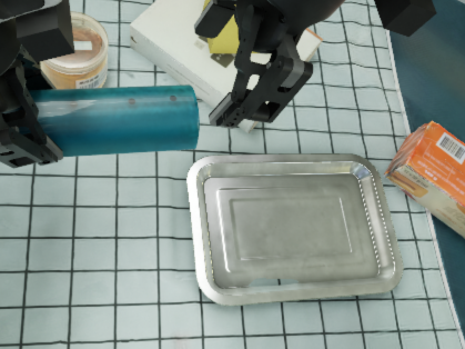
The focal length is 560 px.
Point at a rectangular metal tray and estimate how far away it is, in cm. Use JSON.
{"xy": [330, 266], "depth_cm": 67.4}
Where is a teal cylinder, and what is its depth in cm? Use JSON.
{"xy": [114, 112], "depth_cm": 48.0}
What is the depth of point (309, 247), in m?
0.678
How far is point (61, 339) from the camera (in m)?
0.573
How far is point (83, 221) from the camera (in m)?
0.630
